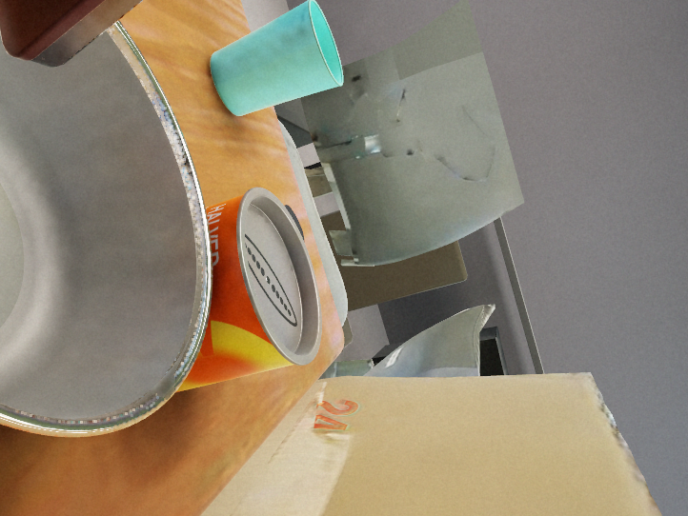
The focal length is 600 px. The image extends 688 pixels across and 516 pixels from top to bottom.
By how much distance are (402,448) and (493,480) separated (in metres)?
0.05

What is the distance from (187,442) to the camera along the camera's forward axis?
0.735 ft

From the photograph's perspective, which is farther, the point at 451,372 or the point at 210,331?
the point at 451,372

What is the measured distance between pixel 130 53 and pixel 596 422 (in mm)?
292

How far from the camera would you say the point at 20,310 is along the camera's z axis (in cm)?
16.4

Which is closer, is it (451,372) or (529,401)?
(529,401)

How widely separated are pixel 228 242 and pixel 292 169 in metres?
0.26

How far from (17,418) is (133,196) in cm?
10.0

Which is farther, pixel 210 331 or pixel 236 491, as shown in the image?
pixel 236 491

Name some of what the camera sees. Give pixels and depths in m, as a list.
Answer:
- teal cup [247, 77]: 0.339 m

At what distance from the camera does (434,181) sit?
137.7cm

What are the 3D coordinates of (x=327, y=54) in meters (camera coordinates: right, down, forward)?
(-0.011, -0.123, 0.370)

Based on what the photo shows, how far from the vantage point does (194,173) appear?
0.18 meters

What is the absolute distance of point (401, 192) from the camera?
1.39m

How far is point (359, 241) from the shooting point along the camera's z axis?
139.6 cm

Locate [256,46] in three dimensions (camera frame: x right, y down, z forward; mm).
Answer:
(-49, -117, 335)

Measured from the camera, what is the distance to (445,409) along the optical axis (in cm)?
36.3

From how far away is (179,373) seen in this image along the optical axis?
145 mm
